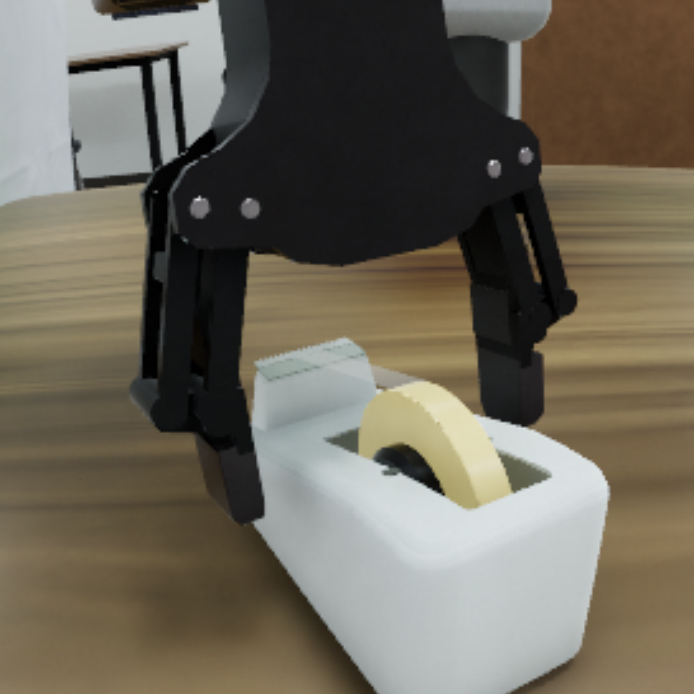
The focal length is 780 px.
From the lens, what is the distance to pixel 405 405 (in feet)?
0.558

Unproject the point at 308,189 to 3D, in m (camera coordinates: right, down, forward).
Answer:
(-0.007, -0.031, 0.154)

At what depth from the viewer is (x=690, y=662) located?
17.0 cm

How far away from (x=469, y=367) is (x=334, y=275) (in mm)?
125

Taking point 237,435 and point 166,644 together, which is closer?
point 237,435

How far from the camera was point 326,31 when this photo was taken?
149 mm

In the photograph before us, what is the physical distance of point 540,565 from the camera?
15.0 cm

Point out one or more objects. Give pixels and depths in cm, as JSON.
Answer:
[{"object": "white tape dispenser", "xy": [474, 588], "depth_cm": 14.2}]

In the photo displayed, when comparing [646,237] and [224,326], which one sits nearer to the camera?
[224,326]

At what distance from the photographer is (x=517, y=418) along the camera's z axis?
0.198 m

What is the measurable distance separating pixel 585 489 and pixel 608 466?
0.106 meters

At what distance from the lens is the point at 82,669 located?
0.176 m

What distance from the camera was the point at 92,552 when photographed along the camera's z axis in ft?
0.714

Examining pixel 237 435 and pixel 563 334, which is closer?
pixel 237 435

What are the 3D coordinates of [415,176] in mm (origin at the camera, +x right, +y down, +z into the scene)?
(15, -37, 165)

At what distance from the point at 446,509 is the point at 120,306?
28.8cm

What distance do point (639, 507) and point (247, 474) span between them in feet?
0.428

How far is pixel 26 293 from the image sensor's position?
422 millimetres
